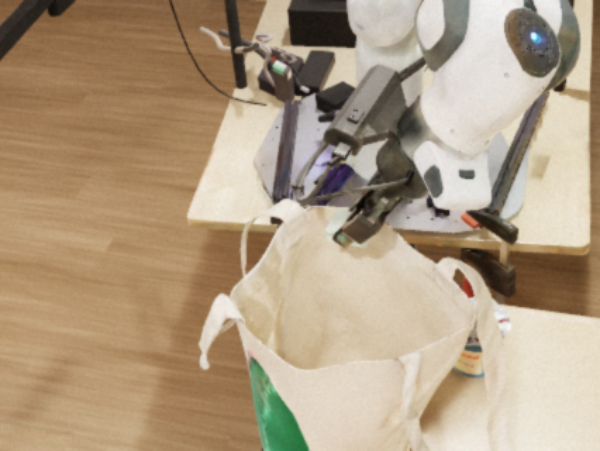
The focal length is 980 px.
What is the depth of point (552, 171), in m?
1.743
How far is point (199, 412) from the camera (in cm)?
242.5
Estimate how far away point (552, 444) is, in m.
1.356
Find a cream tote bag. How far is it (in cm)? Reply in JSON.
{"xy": [314, 298], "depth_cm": 133.9}
